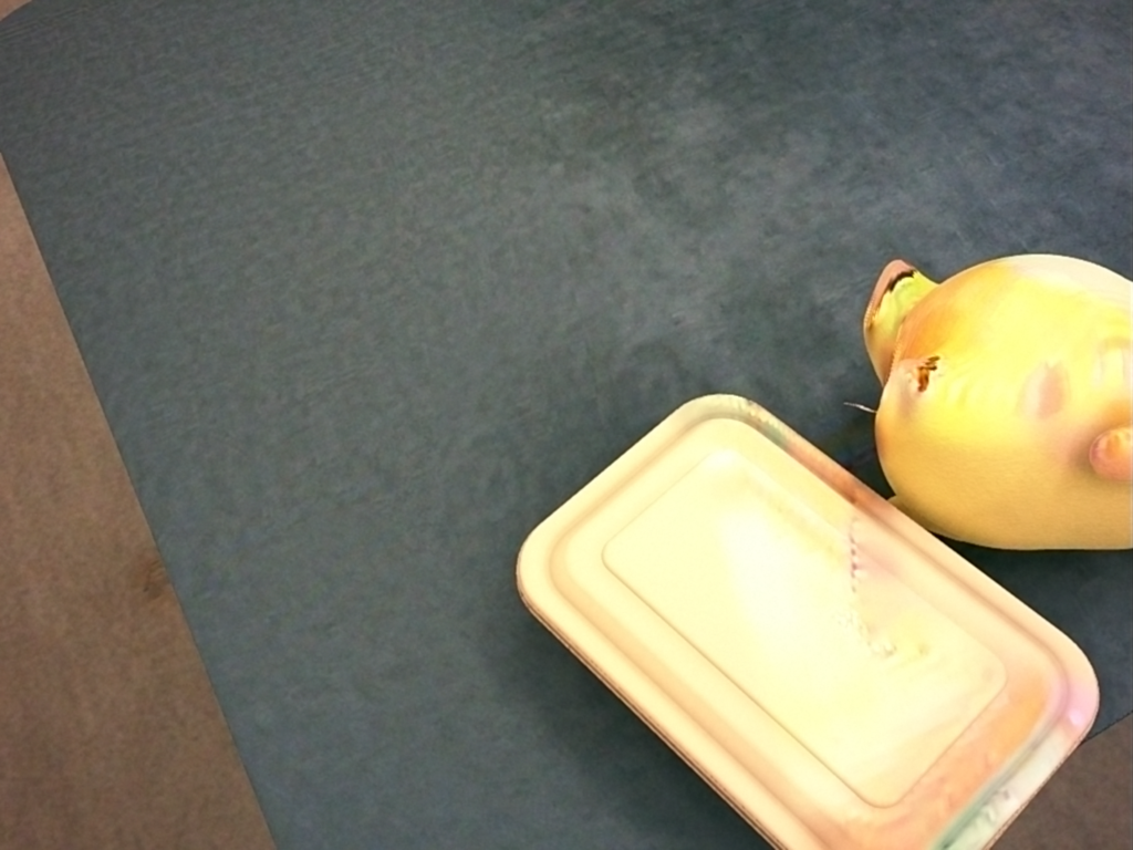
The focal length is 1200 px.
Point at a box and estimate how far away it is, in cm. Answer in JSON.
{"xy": [799, 677], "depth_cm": 41.8}
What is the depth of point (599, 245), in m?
0.63
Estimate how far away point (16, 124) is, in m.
0.72
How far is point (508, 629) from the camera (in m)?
0.51
